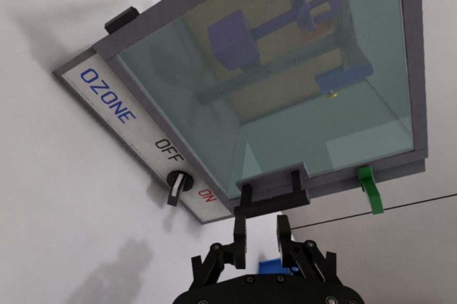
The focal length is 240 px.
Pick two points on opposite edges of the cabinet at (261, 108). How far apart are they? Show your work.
Physical size ≈ 26.8 cm
Opposite edges: (94, 115), (426, 103)
Apparent size = √((426 - 94)² + (115 - 103)²) = 332 px
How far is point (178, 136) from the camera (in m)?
0.206
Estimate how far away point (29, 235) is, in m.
0.143
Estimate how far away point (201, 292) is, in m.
0.115
